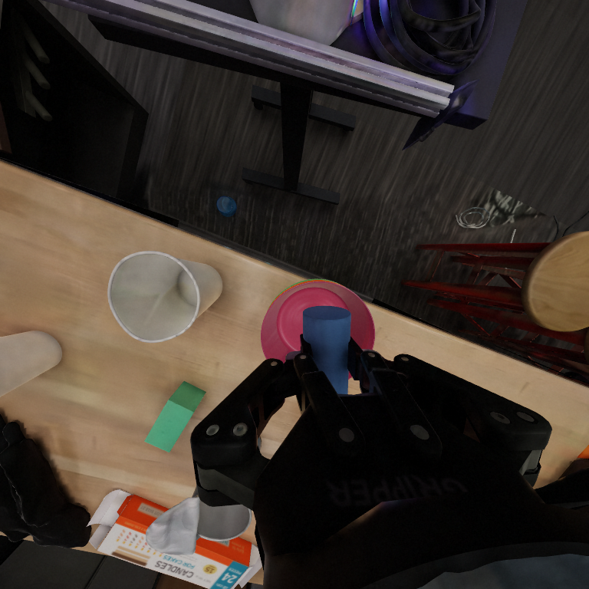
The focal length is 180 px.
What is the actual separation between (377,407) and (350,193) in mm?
1325

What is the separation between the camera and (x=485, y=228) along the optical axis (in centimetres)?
122.5

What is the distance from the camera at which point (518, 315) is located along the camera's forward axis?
0.858 m

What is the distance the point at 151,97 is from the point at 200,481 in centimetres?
172.7

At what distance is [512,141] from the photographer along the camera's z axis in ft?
3.706

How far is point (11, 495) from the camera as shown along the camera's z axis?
266mm

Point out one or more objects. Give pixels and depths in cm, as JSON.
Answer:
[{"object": "empty white cup", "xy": [141, 297], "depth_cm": 18.6}, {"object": "green block", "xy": [172, 426], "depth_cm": 24.2}, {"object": "stool", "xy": [547, 291], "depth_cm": 60.2}]

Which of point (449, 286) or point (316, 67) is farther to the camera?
point (449, 286)

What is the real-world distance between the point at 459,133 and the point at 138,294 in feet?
5.831

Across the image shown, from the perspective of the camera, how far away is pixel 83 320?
0.814ft

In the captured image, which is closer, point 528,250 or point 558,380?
point 558,380

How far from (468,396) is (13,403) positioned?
1.748 ft

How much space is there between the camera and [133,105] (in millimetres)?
970

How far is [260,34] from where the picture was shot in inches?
9.76

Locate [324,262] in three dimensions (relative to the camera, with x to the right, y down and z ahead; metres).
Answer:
(0.200, -0.216, 1.244)

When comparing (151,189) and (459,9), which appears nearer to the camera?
(459,9)

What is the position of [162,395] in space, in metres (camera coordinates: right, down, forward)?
(-0.197, 0.151, 0.274)

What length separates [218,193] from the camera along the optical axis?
1147mm
